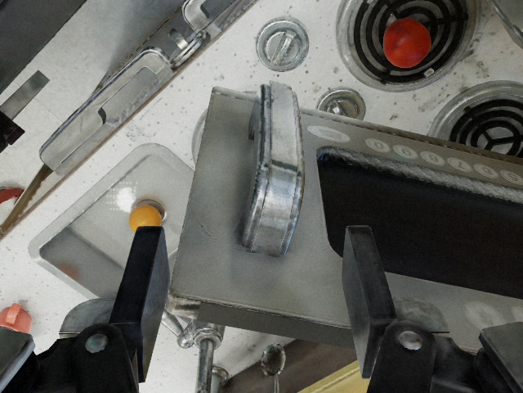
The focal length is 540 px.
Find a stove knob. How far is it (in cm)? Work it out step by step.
Pixel: (281, 51)
Opposite edges: (264, 51), (299, 42)
Span in the image = √((299 − 264)² + (51 − 42)²) = 36 px
Real span ≈ 3.5 cm
Depth = focal length × real span ÷ span in the image = 540 × 3.5 ÷ 36 = 52.5 cm
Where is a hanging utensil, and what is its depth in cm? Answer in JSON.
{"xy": [275, 360], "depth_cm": 68.2}
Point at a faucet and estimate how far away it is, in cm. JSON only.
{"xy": [203, 372], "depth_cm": 62.9}
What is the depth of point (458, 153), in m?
0.323
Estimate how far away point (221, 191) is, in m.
0.230
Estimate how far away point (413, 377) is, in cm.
10.6
